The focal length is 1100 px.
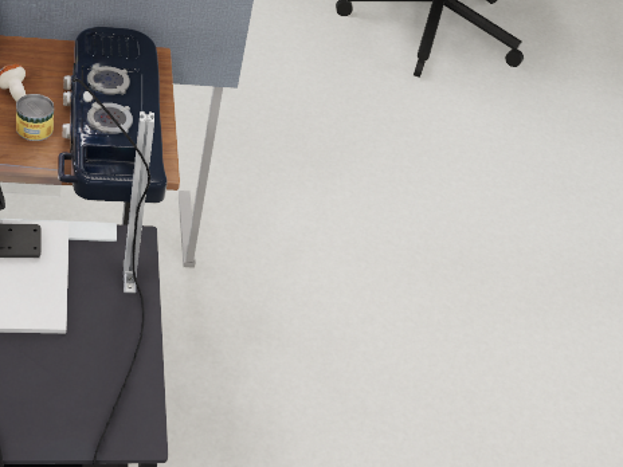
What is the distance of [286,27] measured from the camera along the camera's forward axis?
359.2cm

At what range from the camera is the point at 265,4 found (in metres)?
3.660

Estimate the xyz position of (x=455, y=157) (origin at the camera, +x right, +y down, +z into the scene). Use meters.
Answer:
(0.429, -0.225, 3.288)

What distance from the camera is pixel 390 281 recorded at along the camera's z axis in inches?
113.31

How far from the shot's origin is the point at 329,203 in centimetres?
304.3

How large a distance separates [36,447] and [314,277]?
1.345 metres

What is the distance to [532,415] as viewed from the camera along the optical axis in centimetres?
265.5

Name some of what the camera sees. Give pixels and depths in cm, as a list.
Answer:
- toy mushroom (16, 89): 204.9 cm

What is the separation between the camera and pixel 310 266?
2.861m

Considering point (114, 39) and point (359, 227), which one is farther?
point (359, 227)

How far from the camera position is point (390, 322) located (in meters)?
2.776

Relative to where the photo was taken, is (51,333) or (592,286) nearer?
(51,333)

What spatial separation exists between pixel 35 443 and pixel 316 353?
116.3 cm

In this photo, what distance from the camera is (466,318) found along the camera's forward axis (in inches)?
111.67

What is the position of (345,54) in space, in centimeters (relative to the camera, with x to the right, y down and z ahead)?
(11.0, -57.5, 355.0)

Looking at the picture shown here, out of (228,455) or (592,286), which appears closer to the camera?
(228,455)

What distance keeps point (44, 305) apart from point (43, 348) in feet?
0.257

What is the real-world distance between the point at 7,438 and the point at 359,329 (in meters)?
1.297
